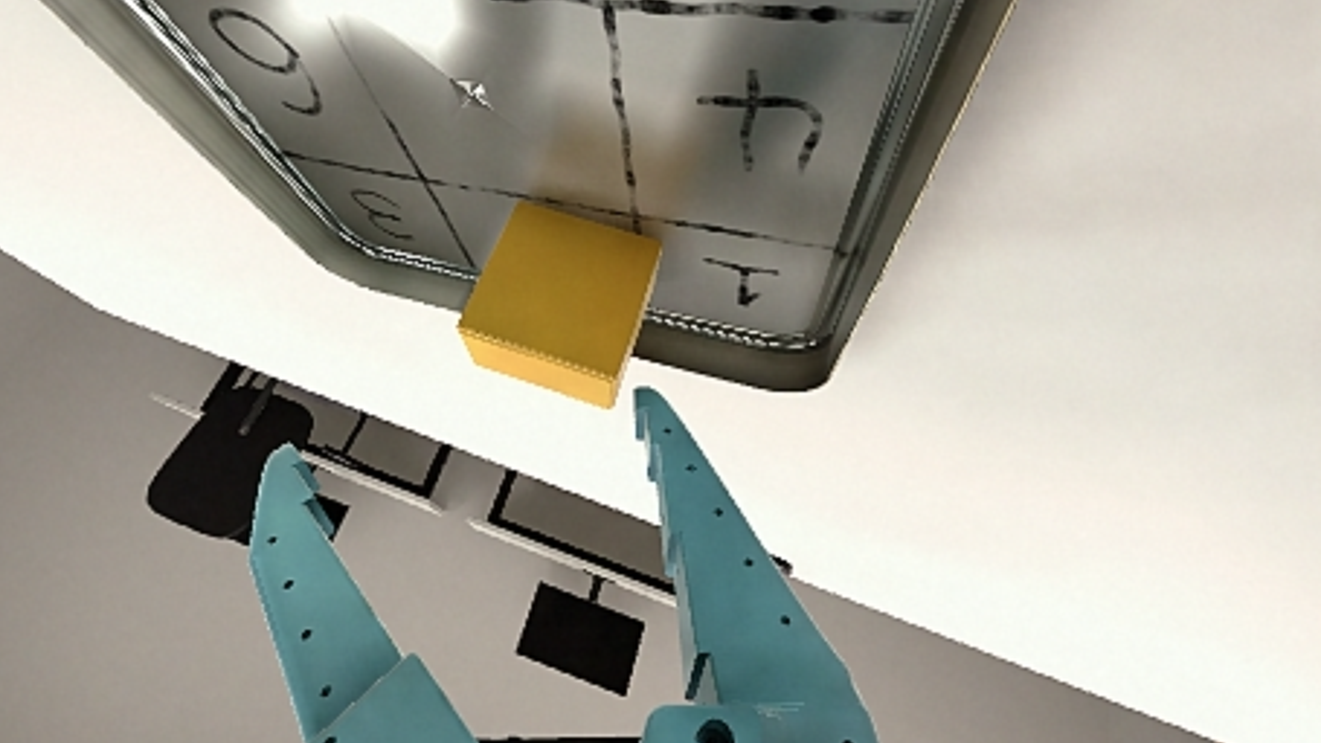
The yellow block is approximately 4 cm in width.
